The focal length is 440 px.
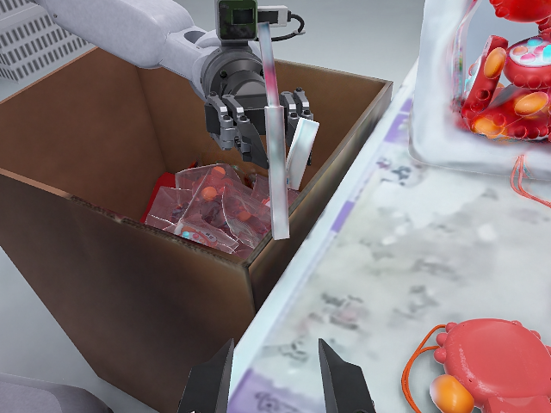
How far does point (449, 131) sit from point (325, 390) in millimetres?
437

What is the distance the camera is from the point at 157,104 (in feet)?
3.203

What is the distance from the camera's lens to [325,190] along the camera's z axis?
555mm

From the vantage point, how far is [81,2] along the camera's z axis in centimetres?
50.5

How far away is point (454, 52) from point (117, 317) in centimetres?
63.1

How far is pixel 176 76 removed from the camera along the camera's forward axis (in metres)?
0.891

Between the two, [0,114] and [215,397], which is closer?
[215,397]

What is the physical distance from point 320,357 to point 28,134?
2.483 feet

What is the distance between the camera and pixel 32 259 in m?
0.748

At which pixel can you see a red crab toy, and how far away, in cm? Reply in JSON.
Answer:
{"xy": [505, 357], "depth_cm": 34.7}

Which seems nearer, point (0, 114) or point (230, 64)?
point (230, 64)

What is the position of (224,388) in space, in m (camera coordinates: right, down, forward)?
(-0.019, 0.067, 0.161)

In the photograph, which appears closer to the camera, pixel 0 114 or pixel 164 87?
pixel 0 114

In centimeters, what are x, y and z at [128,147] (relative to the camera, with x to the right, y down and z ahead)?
(-33.0, -13.3, 98.5)

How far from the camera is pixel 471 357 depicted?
349 millimetres

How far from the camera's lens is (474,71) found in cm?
51.0

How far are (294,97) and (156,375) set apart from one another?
67.5 cm

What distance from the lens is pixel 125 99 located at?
0.934 meters
